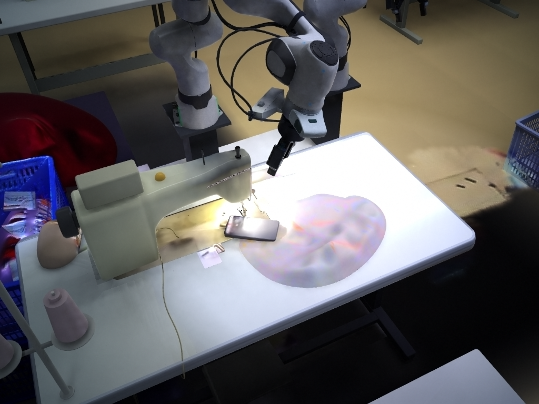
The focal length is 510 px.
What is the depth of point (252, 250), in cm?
140.8
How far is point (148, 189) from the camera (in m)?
1.271
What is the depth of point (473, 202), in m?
2.588
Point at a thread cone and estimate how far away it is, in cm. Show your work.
Location: (60, 315)
Edge pixels: (50, 320), (79, 309)
Size in pixels = √((79 − 50)² + (320 − 309)²) = 31 px
Real size ≈ 5.5 cm
Distance = focal length × real size / size in pixels = 510 × 5.5 / 31 = 90.5 cm
